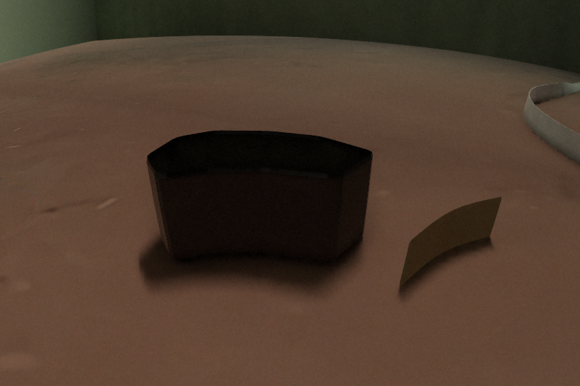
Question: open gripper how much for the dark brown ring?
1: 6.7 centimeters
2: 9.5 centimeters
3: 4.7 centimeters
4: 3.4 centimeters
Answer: 4

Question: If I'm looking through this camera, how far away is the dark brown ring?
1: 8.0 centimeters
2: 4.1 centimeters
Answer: 1

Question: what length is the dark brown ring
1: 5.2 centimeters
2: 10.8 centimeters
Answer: 1

